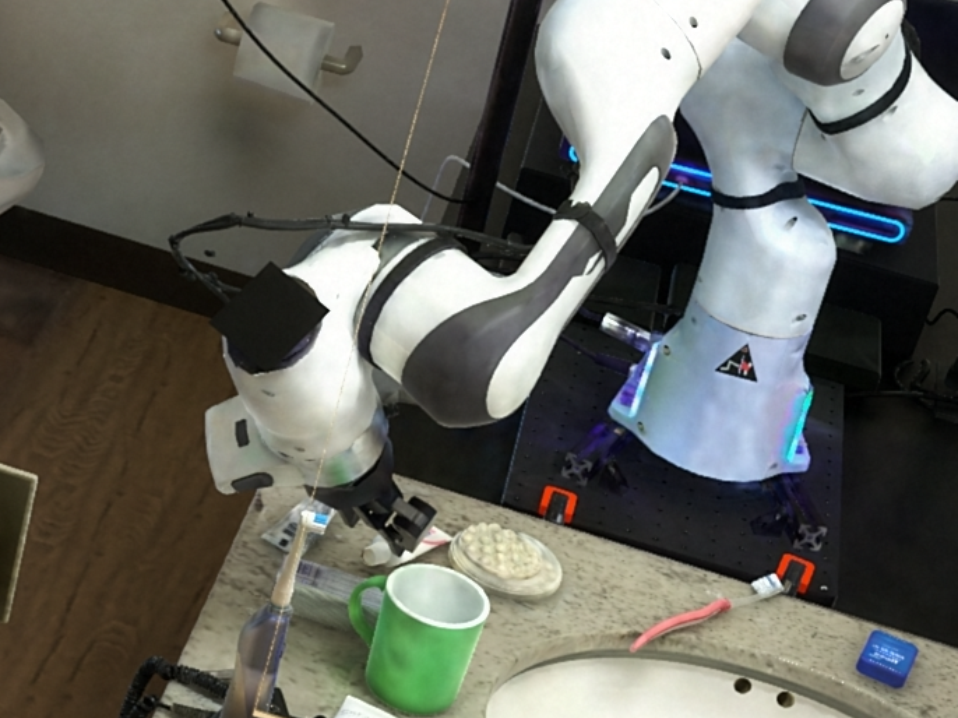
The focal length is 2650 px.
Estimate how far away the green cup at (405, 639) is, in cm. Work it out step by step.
Real size ≈ 10.7 cm
Edges: (382, 701), (434, 565)
Size in the image = √((434 - 382)² + (701 - 565)²) = 146 px
Distance = focal length × real size / size in the image = 2650 × 10.7 / 146 = 194.2 cm
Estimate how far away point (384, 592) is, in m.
1.924
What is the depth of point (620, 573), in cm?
216.4
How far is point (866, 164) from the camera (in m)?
2.193
